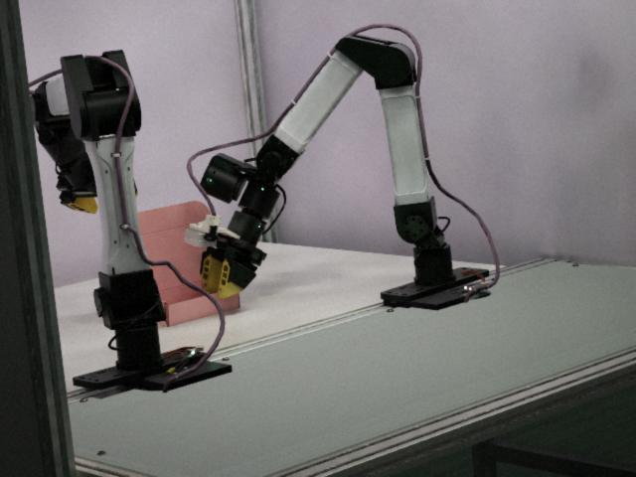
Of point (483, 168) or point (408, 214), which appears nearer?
point (408, 214)

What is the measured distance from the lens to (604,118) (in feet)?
10.34

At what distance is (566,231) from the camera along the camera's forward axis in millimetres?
3261

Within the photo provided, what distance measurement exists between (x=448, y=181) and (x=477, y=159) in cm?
9.0

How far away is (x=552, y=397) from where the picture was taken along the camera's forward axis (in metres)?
2.40

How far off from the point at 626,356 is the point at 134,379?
27.24 inches

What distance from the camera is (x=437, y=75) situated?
3.42 meters

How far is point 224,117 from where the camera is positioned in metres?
3.77

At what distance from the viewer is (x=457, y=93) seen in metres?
3.40

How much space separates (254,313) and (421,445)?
863mm

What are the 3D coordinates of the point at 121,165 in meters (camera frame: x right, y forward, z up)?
(-0.279, 2.632, 0.104)

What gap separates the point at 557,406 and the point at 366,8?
1319 millimetres

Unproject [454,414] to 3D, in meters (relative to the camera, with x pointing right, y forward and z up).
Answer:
(0.174, 2.355, -0.225)

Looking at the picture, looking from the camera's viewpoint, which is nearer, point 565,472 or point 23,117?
point 23,117

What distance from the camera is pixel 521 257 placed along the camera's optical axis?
3354 millimetres

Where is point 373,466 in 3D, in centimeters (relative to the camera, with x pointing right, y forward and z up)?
(6.5, 219.4, -27.1)

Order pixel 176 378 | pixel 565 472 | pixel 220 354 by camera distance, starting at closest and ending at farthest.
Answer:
pixel 176 378
pixel 220 354
pixel 565 472

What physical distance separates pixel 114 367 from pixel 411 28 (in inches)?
42.24

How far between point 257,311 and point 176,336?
18.4 cm

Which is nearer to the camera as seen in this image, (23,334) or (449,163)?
(23,334)

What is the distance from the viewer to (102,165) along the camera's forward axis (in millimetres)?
2624

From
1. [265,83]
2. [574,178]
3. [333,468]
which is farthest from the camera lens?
[265,83]

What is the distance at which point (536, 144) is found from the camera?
129.02 inches
